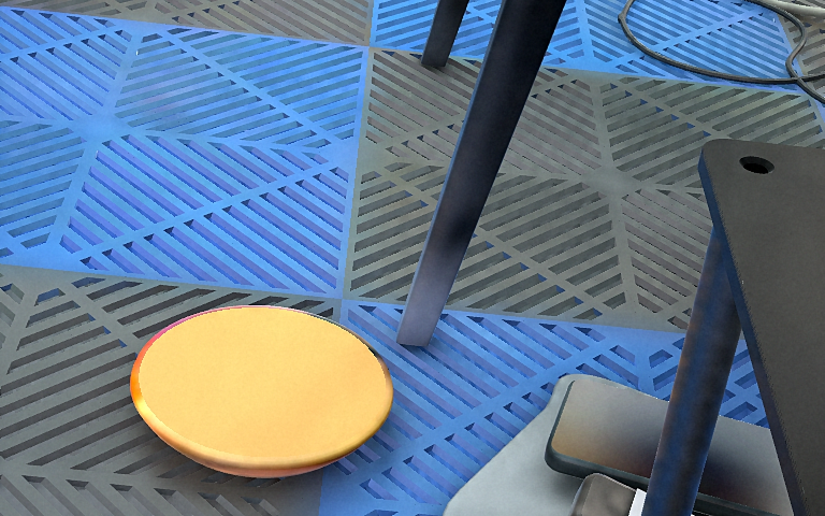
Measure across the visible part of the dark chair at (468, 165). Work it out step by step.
Real span ≈ 3.0 cm
Edge pixels: (451, 159), (496, 177)
Apparent span = √((496 − 451)² + (177 − 159)²) = 48 px
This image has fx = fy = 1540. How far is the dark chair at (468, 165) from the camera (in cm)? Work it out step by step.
Depth = focal length × real span ÷ apparent span = 1540 × 3.0 ÷ 48 = 96.2 cm
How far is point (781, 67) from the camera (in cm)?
142.8
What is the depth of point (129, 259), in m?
1.040
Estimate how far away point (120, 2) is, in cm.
139.3
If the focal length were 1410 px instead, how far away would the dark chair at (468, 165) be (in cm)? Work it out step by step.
Depth = focal length × real span ÷ apparent span = 1410 × 3.0 ÷ 48 = 88.1 cm
